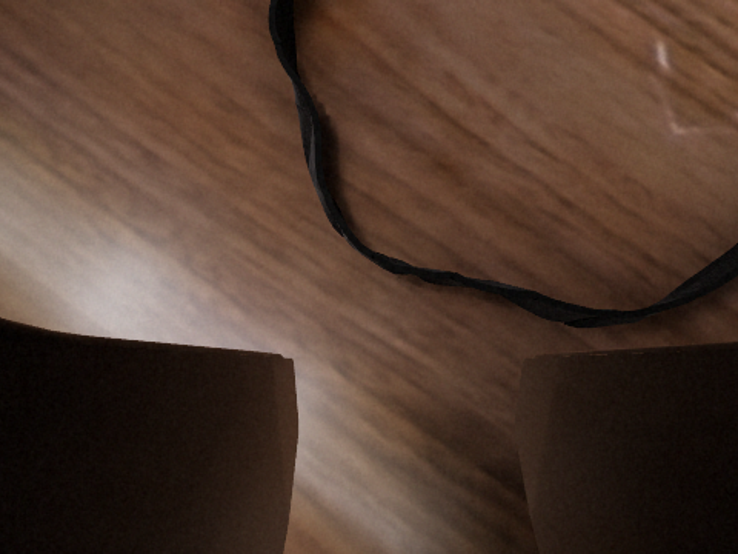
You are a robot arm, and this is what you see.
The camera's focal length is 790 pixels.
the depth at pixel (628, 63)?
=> approximately 168 mm
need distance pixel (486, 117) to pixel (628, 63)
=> approximately 33 mm
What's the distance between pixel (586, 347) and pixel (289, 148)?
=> approximately 73 mm
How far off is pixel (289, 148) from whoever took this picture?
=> approximately 166 mm
